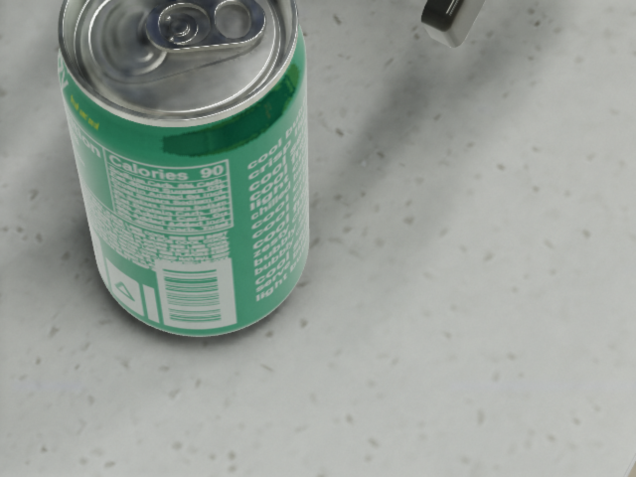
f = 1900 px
Which is nearer in depth, the surface at column 17, row 384 or the green can at column 232, row 85?
A: the surface at column 17, row 384
B: the green can at column 232, row 85
Answer: B
Determine whether the surface at column 432, row 212 or the surface at column 122, row 5 is closer to the camera.
A: the surface at column 432, row 212
B: the surface at column 122, row 5
Answer: B
Where along the depth axis is the surface at column 514, row 205, counting from the camera?
A: 52.6 cm
B: 106.7 cm
Answer: A
